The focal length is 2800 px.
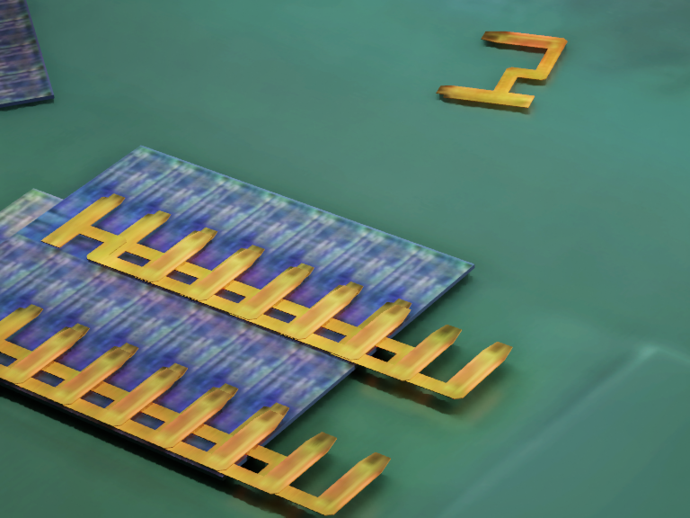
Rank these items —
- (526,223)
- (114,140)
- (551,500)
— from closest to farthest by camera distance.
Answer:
(551,500) < (526,223) < (114,140)

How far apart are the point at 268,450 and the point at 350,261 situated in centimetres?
7.0

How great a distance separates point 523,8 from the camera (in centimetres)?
72.1

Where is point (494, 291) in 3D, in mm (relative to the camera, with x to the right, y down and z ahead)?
(33, 7, 616)

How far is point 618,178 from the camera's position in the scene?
0.651m

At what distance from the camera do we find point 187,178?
65.7cm

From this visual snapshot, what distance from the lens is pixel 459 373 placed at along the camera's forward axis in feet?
1.919

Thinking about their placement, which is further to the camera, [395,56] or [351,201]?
[395,56]

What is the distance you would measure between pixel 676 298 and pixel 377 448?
8.1cm

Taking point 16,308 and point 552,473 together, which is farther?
point 16,308

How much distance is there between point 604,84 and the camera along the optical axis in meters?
0.687

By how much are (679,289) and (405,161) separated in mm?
83

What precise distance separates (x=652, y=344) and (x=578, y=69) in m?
0.118

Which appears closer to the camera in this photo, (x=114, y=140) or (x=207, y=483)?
(x=207, y=483)

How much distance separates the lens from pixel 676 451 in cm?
56.5

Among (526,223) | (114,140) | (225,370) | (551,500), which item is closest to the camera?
(551,500)

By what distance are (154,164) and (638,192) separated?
115mm

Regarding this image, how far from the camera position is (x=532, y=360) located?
594 mm

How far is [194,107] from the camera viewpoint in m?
0.691

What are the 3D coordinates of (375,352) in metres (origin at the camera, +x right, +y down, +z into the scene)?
(0.006, 0.020, 0.596)

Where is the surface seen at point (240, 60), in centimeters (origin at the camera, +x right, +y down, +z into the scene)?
(-2.7, -5.0, 70.8)

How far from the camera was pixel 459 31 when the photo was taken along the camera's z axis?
71.3 cm

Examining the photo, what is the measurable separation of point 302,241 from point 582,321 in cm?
6.9
